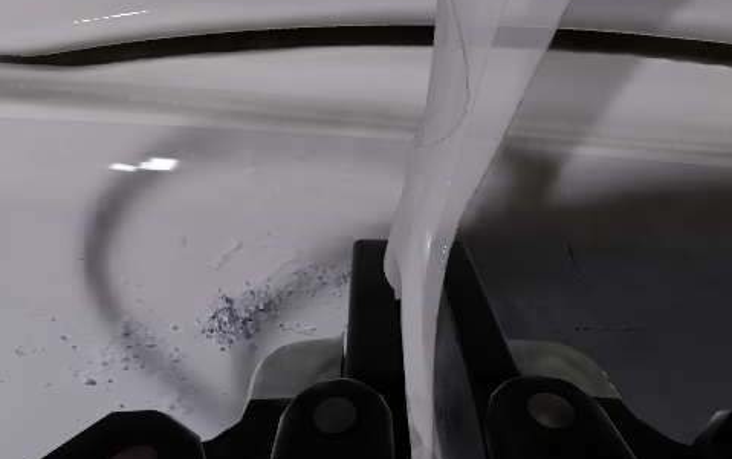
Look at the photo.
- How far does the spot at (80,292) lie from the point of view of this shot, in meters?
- 0.15 m
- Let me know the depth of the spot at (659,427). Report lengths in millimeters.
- 169 mm
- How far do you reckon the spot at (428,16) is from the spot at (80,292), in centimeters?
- 13 cm
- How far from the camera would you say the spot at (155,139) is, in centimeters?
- 13 cm
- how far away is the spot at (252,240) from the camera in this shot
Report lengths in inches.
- 5 in
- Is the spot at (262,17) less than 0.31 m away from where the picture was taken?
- yes
